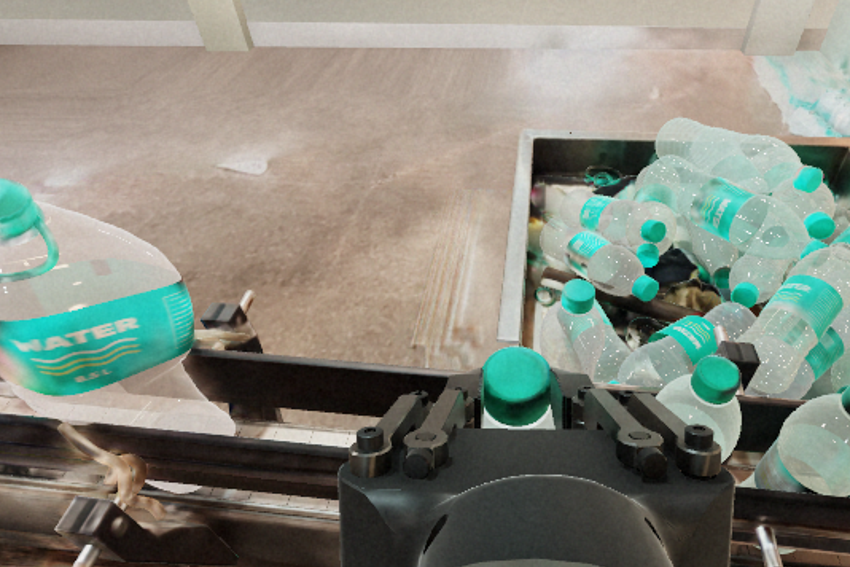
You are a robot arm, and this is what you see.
- approach-axis distance from the gripper tips to the beige rope at (101,456): 16.6 cm
- the beige rope at (101,456) left/right of gripper: left
- Wrist-cam up/down from the gripper's centerline toward the beige rope at (101,456): down
